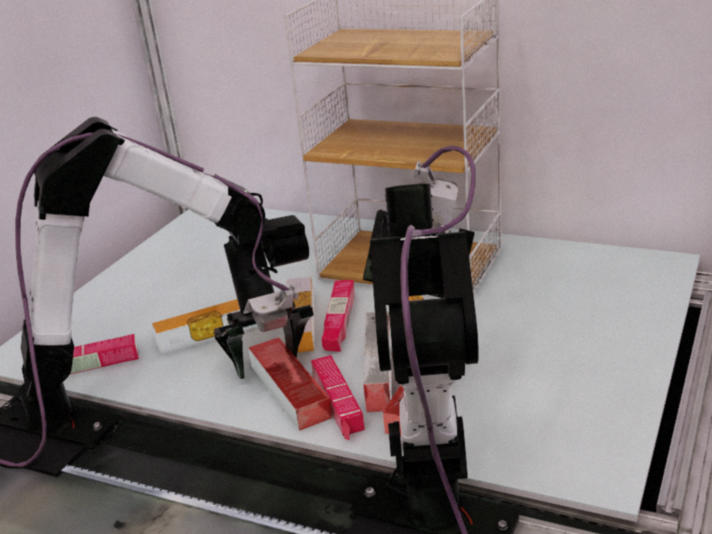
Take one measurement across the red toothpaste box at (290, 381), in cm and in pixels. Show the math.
True size ≈ 6.5 cm
Edges: (273, 395), (306, 370)
Apparent size = sqrt((306 - 273)^2 + (395 - 370)^2) = 41 px
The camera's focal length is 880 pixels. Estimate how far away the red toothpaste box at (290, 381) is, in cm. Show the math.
Distance = focal length * true size / apparent size = 880 * 6.5 / 41 = 139.5 cm
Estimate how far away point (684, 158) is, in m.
1.547
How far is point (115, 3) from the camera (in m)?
1.766
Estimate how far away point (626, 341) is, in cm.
139.6
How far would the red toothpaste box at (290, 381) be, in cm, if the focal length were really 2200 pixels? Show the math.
Distance = focal length * true size / apparent size = 2200 * 6.5 / 41 = 348.8 cm
